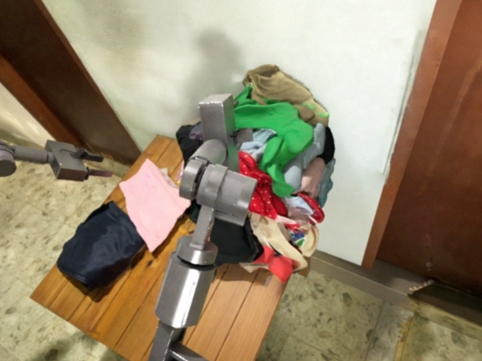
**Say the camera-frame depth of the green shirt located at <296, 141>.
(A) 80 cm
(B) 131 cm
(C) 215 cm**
A

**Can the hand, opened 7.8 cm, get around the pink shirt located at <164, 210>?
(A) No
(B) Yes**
A

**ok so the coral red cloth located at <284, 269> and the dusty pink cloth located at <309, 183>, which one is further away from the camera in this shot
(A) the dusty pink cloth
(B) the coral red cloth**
B

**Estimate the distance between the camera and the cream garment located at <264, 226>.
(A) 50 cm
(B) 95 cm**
B

